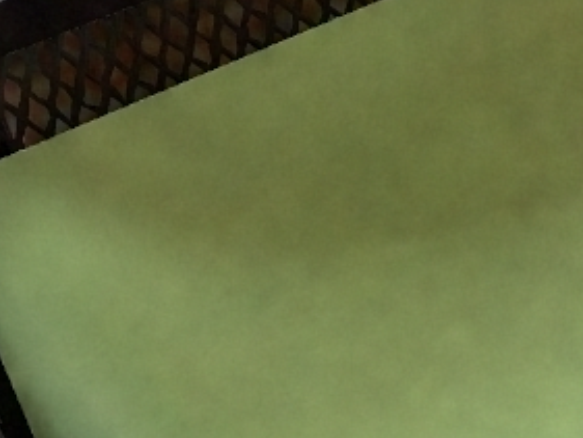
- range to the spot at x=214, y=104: 28.0 centimeters
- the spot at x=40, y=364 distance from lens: 27.6 centimeters
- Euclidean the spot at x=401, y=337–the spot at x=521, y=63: 3.3 centimeters
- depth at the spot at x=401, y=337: 27.9 centimeters
